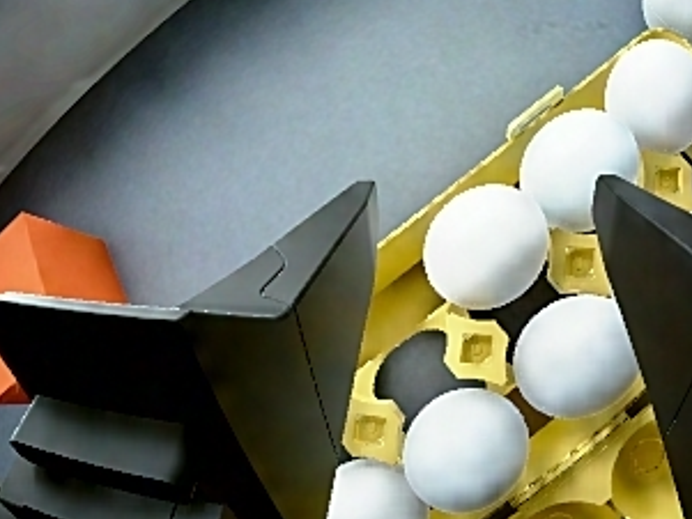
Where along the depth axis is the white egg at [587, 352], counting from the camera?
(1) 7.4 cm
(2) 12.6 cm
2
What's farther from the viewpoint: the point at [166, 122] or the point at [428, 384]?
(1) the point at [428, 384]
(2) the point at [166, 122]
2
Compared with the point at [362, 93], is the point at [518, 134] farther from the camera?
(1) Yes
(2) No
2
